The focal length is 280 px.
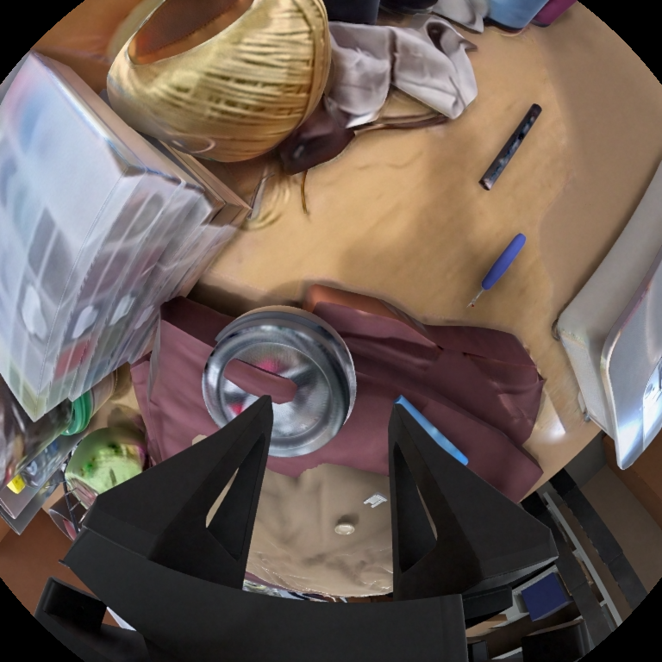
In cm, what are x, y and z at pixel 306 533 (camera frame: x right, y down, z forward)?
(-1.7, 14.3, 16.5)

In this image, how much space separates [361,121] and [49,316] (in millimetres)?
176

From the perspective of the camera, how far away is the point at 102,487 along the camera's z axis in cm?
14.3

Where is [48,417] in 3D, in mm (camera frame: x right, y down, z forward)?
(-185, 57, 114)

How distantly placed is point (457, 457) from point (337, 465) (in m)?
0.09

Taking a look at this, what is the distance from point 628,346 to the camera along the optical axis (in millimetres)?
104

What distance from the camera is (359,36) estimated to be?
0.324 ft

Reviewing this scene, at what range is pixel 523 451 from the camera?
203 millimetres

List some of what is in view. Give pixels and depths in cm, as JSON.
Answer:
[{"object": "clear plastic box", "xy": [174, 261], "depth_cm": 11.5}, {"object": "beige fabric scraps", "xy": [427, 60], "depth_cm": 10.6}, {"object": "maroon cloth", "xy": [492, 386], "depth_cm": 16.7}, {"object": "blue seam ripper", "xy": [500, 267], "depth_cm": 15.6}]

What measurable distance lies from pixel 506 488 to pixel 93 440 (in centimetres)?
37.4

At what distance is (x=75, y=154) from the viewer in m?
0.04

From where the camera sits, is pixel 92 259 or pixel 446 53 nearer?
pixel 92 259

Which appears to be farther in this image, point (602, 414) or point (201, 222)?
point (602, 414)

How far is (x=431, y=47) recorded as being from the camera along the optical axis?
102 mm

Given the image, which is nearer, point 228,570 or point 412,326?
point 228,570

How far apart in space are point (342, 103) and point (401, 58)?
4.8 cm

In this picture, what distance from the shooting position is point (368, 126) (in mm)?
137

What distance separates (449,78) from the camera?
112 millimetres
